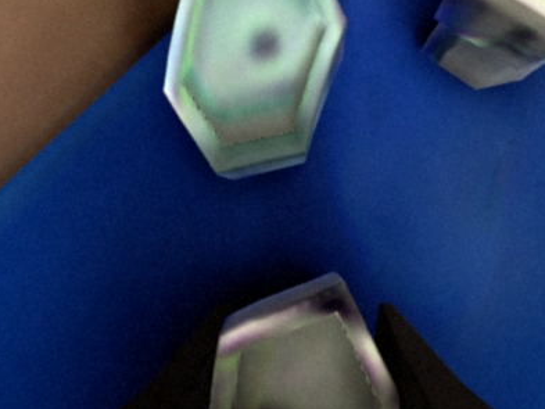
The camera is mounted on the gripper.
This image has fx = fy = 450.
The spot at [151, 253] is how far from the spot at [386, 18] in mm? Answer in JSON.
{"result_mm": 106}
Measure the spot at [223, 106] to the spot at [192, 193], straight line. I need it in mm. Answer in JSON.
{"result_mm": 53}
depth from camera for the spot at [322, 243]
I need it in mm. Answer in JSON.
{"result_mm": 142}
